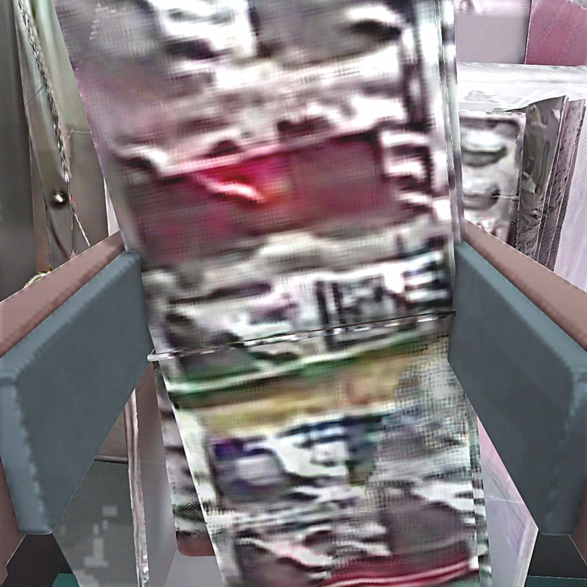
Can you estimate how far the scissors at (42, 129) is from the spot at pixel (97, 124)?
[A] 38.2 cm
[B] 27.3 cm
[C] 19.4 cm
[D] 13.9 cm
-> [C] 19.4 cm
Can you estimate how far the spot at pixel (435, 431) is from the spot at pixel (168, 101)?
[A] 7.1 cm
[B] 13.2 cm
[C] 24.5 cm
-> [A] 7.1 cm
Can you estimate how far the spot at pixel (95, 469) is from the spot at pixel (579, 134)?
[A] 154.9 cm
[B] 74.7 cm
-> [B] 74.7 cm
Can you estimate how far the spot at pixel (32, 141) is from the spot at pixel (290, 132)?
[A] 11.7 cm
[B] 21.4 cm
-> [B] 21.4 cm
the depth at the spot at pixel (168, 101)?
[A] 31.1 cm
[B] 15.5 cm
[C] 3.8 cm
[D] 7.7 cm
-> [D] 7.7 cm
I'd like the distance from the camera to the scissors at (42, 129).
[A] 50.8 cm
[B] 105.3 cm
[C] 24.5 cm
[D] 218.1 cm
-> [C] 24.5 cm
Is the spot at pixel (32, 141) set back farther from the camera than the spot at pixel (95, 469)?
[A] No
[B] Yes
-> [A] No
